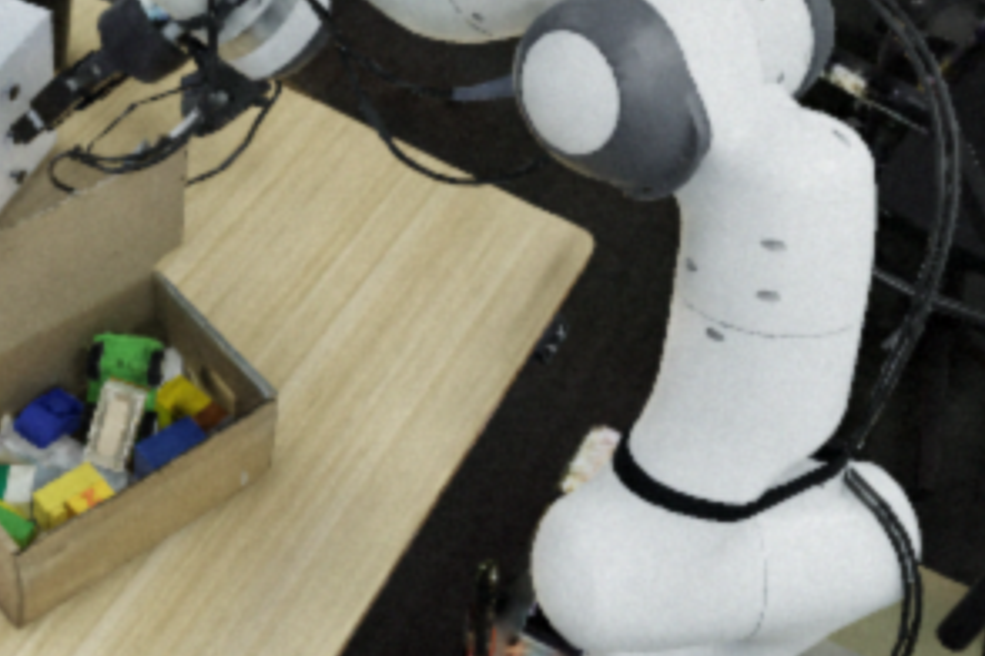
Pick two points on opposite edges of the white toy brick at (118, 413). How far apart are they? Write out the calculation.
Actual size: about 7.1 cm
Endpoints: (103, 466), (128, 381)
Size in pixels = sqrt((128 - 103)^2 + (466 - 381)^2) = 89 px
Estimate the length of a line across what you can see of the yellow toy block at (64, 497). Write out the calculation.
Actual size: about 5.4 cm
Endpoints: (33, 516), (99, 478)
Size in pixels = sqrt((99 - 33)^2 + (516 - 478)^2) = 76 px
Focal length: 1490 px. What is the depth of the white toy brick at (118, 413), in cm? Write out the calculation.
Depth = focal length * actual size / size in pixels = 1490 * 7.1 / 89 = 118.9 cm
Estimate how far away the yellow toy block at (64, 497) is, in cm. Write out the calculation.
Depth = focal length * actual size / size in pixels = 1490 * 5.4 / 76 = 105.9 cm
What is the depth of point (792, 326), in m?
0.825
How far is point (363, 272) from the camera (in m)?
1.385
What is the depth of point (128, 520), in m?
1.100
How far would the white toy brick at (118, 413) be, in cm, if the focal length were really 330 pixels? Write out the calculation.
Depth = focal length * actual size / size in pixels = 330 * 7.1 / 89 = 26.3 cm
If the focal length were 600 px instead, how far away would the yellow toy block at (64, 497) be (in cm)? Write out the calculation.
Depth = focal length * actual size / size in pixels = 600 * 5.4 / 76 = 42.6 cm
